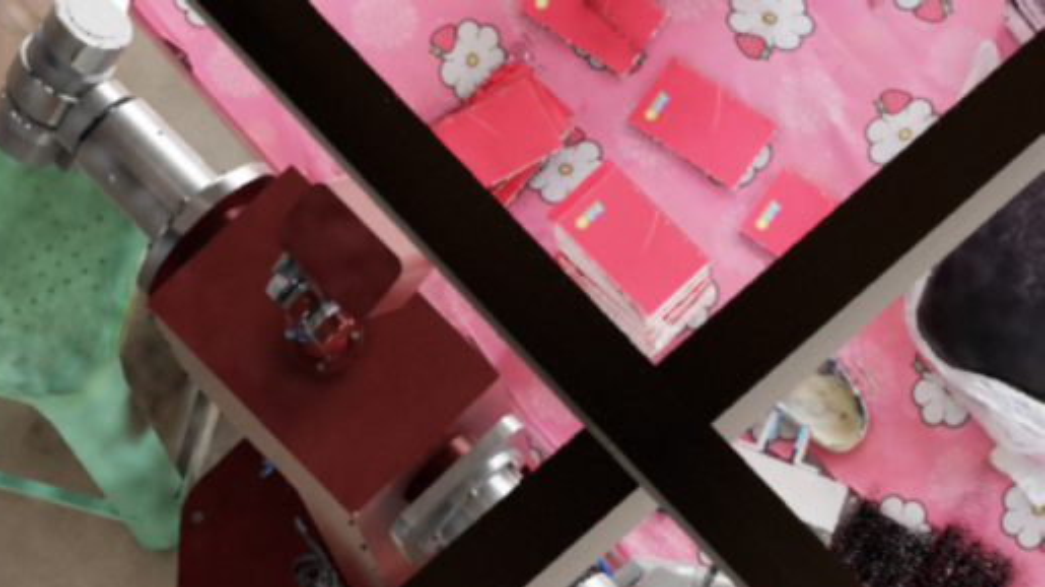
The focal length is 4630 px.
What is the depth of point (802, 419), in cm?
448.5
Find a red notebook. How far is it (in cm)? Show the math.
Pixel: (725, 131)
Opposite edges: (649, 87), (756, 158)
Apparent size = sqrt((756 - 649)^2 + (158 - 87)^2) = 128 px
Physical size: about 12.9 cm
Distance from the camera = focal length * physical size / apparent size = 4630 * 12.9 / 128 = 466.6 cm
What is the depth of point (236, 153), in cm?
549.2
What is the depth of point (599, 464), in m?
2.785
